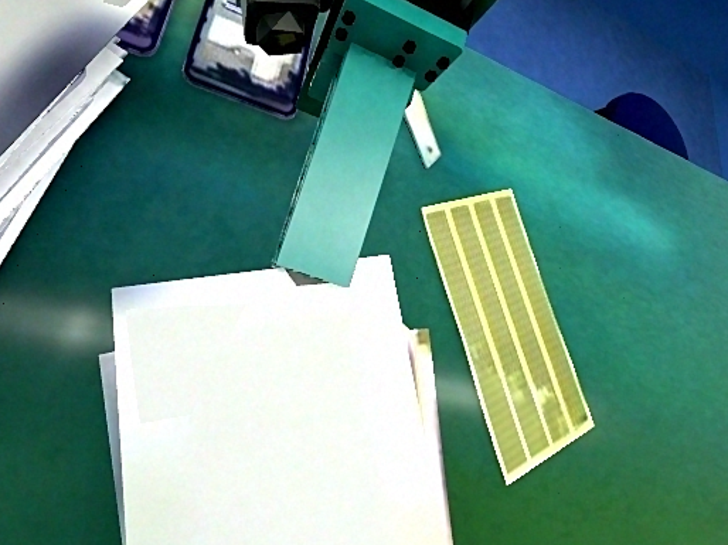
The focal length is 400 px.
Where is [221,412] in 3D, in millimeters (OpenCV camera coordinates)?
(-42, 40, 115)

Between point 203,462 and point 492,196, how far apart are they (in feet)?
0.964

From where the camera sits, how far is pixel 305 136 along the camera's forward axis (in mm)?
268

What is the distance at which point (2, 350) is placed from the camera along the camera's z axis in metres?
0.178

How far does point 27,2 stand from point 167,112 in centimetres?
10.0

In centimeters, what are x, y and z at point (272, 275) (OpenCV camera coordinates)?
(-3.0, 0.0, 12.6)

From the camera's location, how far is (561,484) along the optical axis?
32.2 centimetres

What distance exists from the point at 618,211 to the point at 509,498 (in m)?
0.286

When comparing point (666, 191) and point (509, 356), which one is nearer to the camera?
point (509, 356)

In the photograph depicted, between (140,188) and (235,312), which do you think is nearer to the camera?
(235,312)

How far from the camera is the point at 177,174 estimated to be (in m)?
0.226

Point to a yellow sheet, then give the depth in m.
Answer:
(543,408), 0.324 m

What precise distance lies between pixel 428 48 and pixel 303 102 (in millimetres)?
95

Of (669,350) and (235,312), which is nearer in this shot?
(235,312)

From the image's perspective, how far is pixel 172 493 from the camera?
0.355ft

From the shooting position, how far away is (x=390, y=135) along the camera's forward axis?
0.426 ft

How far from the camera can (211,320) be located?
0.387 feet

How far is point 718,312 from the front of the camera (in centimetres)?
45.9
